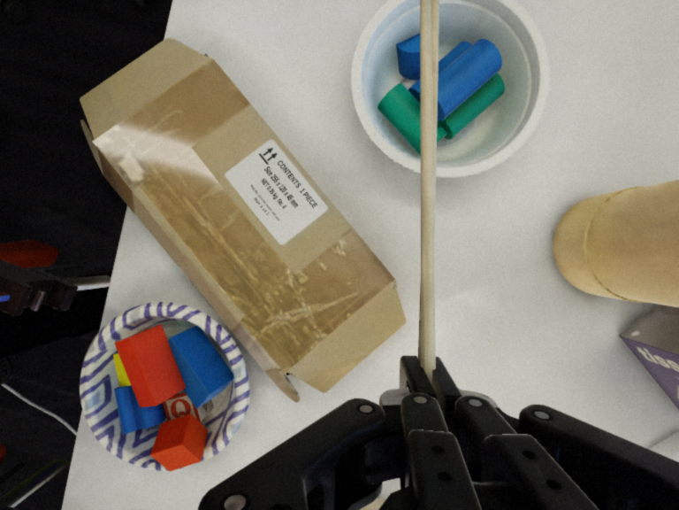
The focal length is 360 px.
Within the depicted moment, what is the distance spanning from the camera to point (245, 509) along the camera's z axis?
0.238ft

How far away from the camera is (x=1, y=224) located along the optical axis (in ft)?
3.700

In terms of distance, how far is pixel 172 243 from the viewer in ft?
0.956

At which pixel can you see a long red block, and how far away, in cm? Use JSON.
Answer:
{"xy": [161, 382], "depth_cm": 29.8}

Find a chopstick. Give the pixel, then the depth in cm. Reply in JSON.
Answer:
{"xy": [426, 26], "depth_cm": 15.3}

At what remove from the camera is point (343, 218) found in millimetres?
299

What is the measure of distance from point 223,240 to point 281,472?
9.10 inches

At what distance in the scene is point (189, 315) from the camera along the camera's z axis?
12.26 inches

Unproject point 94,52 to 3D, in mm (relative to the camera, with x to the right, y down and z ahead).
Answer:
(-760, -626, 1110)

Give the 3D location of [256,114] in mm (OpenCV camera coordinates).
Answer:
(-69, -117, 300)

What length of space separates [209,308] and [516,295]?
0.976 ft

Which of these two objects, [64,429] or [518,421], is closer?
[518,421]

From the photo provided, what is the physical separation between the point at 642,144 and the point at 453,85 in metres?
0.206

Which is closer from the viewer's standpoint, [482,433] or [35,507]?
[482,433]

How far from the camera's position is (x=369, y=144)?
0.344 meters

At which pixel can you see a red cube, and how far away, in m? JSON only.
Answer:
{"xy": [176, 440], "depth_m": 0.296}

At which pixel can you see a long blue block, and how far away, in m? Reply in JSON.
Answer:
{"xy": [210, 366], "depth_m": 0.316}

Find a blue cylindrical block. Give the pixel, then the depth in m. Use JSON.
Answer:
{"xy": [462, 78], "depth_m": 0.278}

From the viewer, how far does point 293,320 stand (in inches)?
11.41

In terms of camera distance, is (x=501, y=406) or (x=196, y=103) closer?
(x=196, y=103)

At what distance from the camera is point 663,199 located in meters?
0.231

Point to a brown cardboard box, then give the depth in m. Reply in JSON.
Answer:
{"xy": [333, 304], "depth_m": 0.293}

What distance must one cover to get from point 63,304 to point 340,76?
0.310 metres
